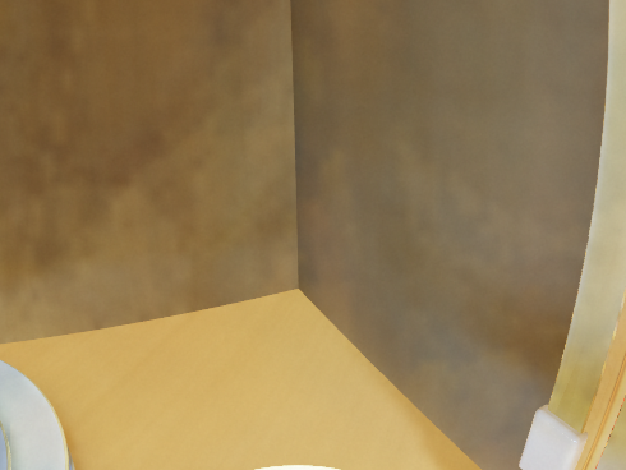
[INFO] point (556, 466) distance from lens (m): 0.18
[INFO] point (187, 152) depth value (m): 0.38
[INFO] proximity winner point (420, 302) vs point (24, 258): point (420, 302)
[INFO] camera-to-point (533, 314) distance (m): 0.22
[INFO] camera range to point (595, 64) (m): 0.16
